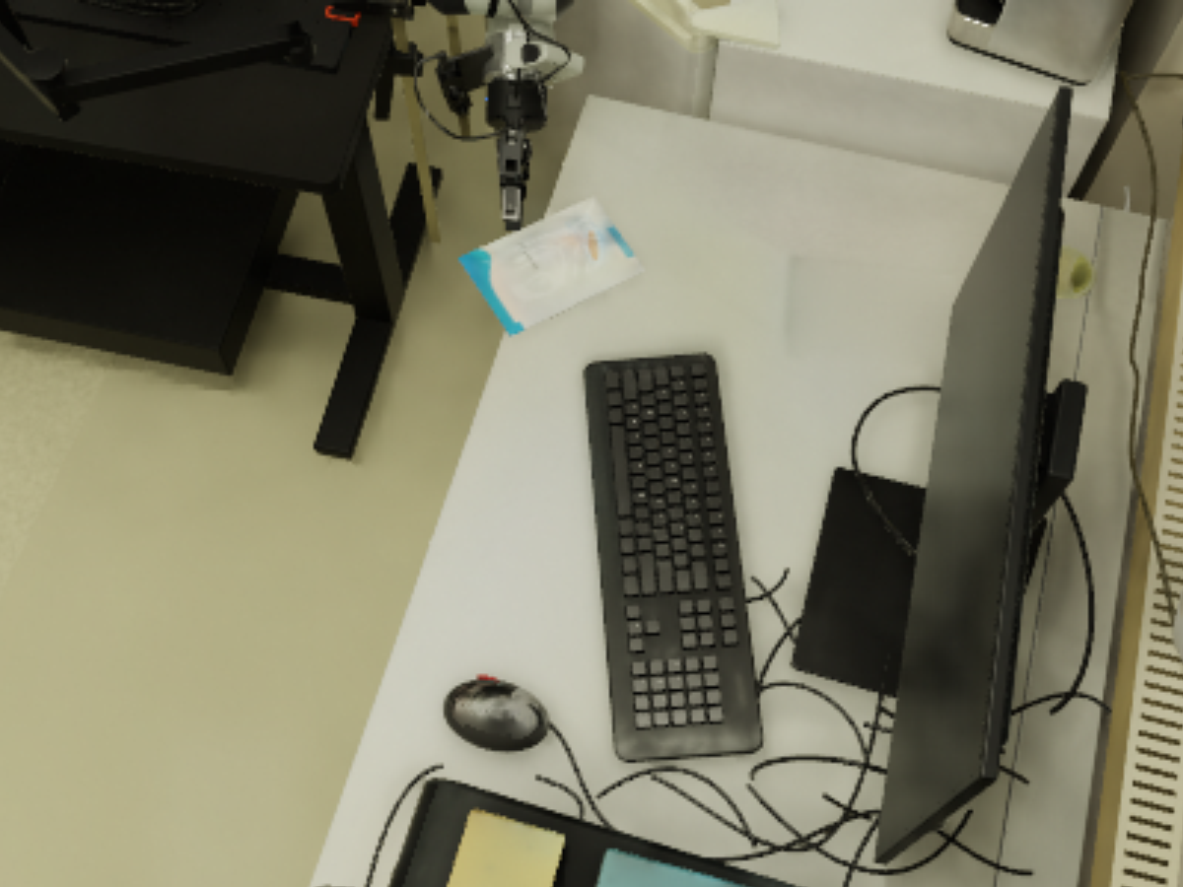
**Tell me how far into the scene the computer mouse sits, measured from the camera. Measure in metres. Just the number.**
1.42

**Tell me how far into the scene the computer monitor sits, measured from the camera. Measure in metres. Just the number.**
1.07

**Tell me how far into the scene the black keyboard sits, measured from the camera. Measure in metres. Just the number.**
1.50

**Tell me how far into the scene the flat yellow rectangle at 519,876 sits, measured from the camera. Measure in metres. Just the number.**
0.90

